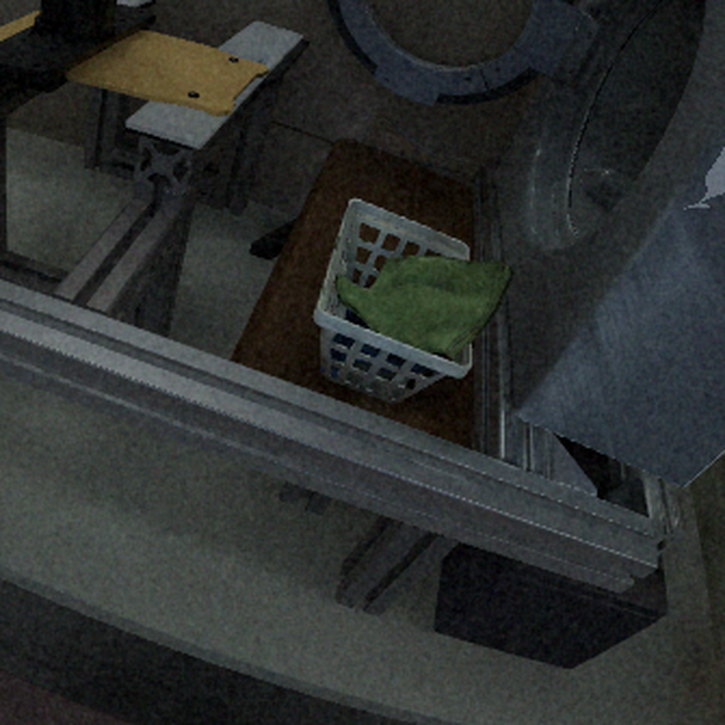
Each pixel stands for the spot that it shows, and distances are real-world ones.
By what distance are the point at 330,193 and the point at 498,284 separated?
0.249 meters

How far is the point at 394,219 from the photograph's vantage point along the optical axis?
47.2cm

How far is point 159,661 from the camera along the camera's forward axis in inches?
40.21

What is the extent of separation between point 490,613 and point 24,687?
0.325m

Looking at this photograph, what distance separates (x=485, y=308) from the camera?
397mm

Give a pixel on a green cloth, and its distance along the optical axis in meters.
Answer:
(431, 304), 0.403 meters

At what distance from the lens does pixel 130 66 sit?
0.433 metres

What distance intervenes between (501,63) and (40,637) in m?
1.131

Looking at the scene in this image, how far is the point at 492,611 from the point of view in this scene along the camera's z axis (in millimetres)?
426

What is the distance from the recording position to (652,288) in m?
0.326

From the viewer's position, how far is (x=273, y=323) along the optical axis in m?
0.443

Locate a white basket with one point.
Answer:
(368, 213)

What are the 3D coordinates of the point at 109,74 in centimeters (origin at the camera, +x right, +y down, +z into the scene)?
(-18.0, -21.8, 41.2)

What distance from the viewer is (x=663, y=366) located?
359 mm

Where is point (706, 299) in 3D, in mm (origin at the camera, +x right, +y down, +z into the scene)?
(195, -37, 323)

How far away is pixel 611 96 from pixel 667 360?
30.5 cm
